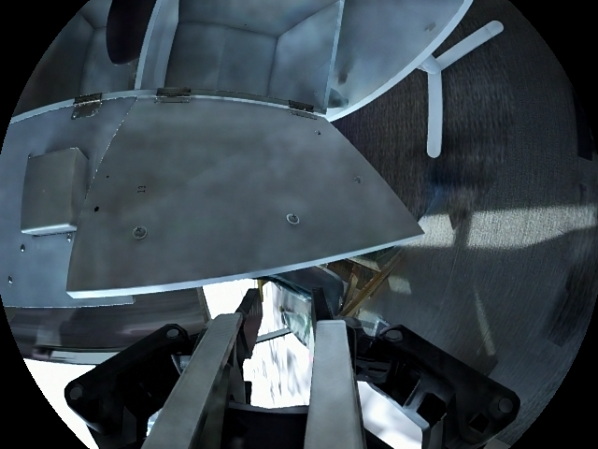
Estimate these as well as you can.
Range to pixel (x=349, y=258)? 46.7 in
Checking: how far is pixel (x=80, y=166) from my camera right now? 5.2 in
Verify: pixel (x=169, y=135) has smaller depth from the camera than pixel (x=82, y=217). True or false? false
